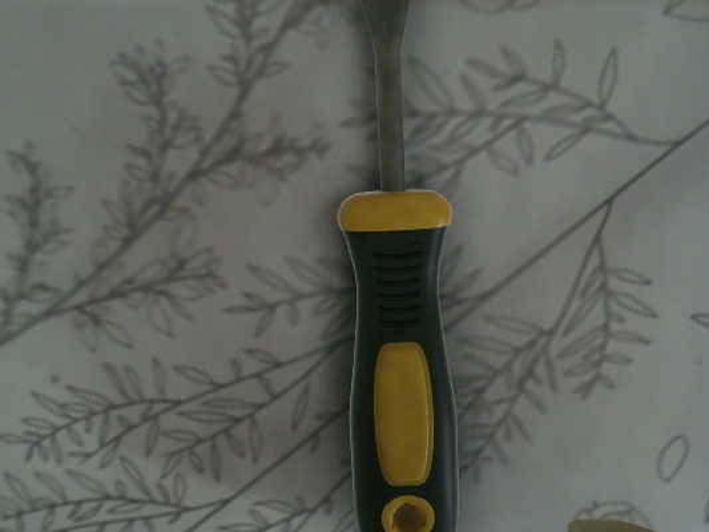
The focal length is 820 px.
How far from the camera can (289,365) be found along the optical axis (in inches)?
5.39

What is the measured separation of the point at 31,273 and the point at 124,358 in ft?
0.067

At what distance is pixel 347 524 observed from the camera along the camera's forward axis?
0.467 feet

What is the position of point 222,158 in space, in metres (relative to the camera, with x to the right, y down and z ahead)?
(-0.021, -0.017, 0.131)

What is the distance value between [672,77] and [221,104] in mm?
71

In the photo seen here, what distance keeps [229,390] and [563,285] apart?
0.058 m

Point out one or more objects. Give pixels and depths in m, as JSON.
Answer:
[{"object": "long yellow black file", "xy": [391, 318], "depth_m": 0.123}]

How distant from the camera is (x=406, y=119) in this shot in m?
0.130

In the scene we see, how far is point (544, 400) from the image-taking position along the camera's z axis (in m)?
0.138

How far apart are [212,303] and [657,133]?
77mm

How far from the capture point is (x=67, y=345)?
13.6 centimetres

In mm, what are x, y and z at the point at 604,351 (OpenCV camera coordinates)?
(42, 14, 137)

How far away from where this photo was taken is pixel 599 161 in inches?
5.15

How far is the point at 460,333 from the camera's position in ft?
0.446

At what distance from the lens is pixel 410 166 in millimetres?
131
